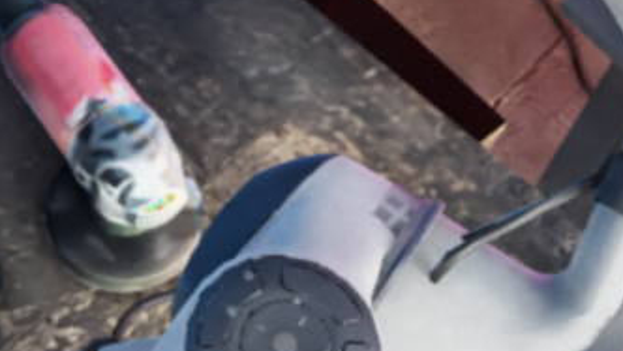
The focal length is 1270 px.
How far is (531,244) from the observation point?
0.974m

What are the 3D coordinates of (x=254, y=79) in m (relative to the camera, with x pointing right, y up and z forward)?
(-0.046, 0.076, 1.011)

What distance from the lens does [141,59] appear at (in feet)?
3.292

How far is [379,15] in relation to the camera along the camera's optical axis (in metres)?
1.662

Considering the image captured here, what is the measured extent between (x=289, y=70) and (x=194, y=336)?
1.989 feet

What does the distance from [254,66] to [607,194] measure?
561 mm

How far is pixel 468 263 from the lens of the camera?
20.21 inches

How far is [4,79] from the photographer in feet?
3.191

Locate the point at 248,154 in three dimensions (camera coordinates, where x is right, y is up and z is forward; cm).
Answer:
(-4.8, 1.6, 97.4)

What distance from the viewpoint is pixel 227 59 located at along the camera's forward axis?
1.017 m

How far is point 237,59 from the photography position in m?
1.019

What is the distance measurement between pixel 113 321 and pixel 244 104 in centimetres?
21.3

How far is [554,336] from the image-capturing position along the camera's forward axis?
495 millimetres

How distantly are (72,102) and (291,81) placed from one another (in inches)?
8.36

